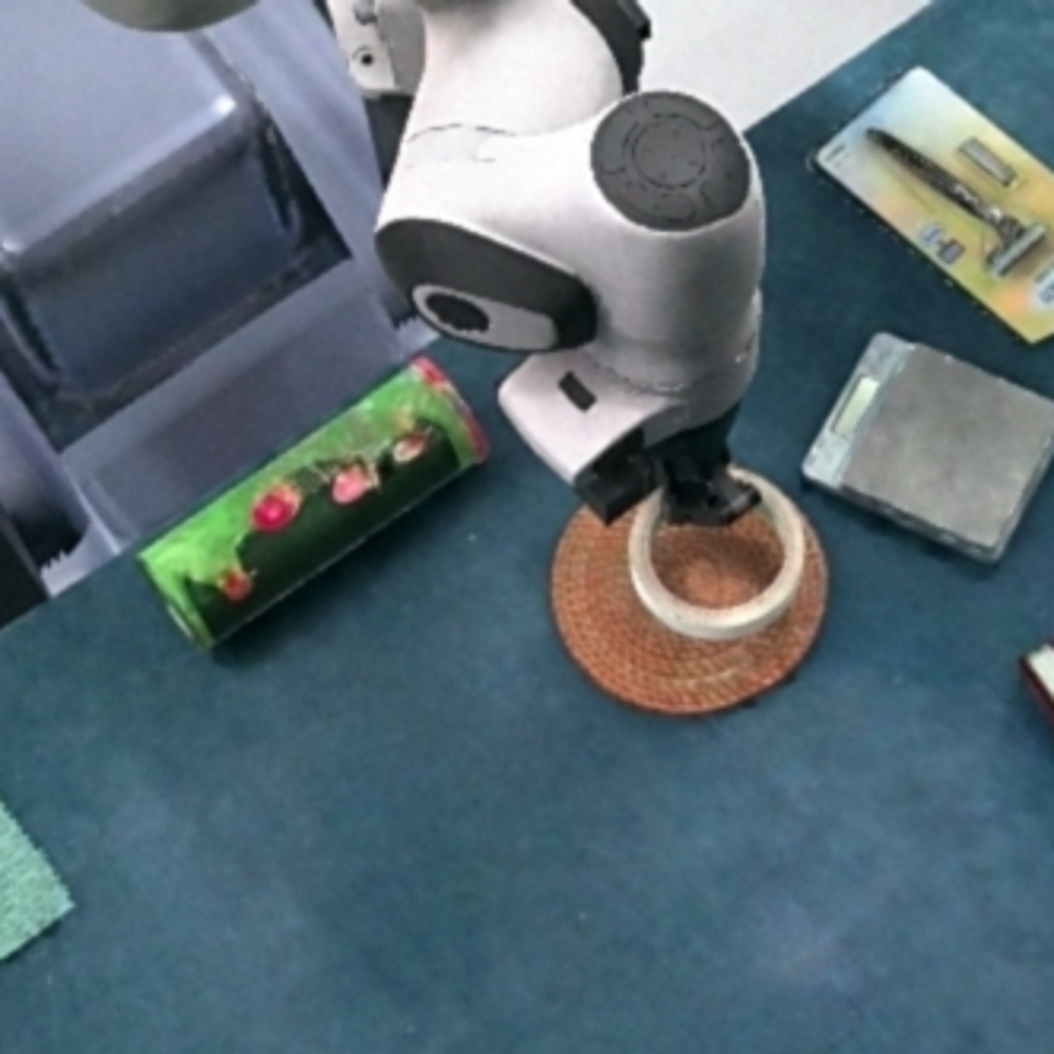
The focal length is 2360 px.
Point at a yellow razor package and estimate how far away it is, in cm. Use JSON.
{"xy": [953, 169], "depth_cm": 142.3}
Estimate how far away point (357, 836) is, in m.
1.355
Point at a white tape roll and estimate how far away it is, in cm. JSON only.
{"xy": [687, 623], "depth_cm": 132.1}
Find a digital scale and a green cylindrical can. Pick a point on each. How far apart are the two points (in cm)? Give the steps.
Digital scale: pixel (973, 423), depth ~ 137.7 cm
Green cylindrical can: pixel (239, 553), depth ~ 134.2 cm
Difference across the image ~ 43.2 cm
Depth difference = 137.7 - 134.2 = 3.5 cm
Distance = sqrt(difference across the image**2 + depth difference**2) = sqrt(43.2**2 + 3.5**2) = 43.3 cm
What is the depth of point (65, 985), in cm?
134.4
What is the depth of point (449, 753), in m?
1.365
